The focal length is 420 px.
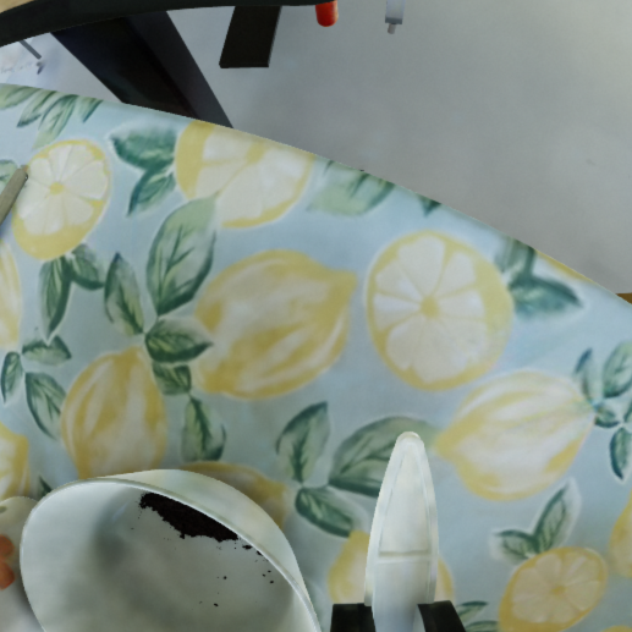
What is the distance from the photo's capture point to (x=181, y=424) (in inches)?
7.68

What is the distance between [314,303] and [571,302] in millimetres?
133

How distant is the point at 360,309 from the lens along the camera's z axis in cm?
19.5

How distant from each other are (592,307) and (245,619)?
0.26 metres

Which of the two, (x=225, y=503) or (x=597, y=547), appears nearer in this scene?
(x=225, y=503)

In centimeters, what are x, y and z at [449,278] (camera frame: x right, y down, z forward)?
(6.4, -1.9, 19.3)

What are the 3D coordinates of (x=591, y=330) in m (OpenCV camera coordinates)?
(0.146, 0.006, 0.187)

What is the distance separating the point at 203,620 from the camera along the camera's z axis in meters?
0.19

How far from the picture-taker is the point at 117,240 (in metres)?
0.20

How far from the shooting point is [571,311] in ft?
0.62

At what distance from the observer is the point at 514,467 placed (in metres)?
0.19

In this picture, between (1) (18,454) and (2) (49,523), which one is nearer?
(2) (49,523)

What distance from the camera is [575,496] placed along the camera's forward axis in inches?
7.31

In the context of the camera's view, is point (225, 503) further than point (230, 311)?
No

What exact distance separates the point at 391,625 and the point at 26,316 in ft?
0.80

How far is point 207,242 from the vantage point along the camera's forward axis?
7.72 inches

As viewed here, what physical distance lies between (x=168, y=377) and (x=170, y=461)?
1.75 inches
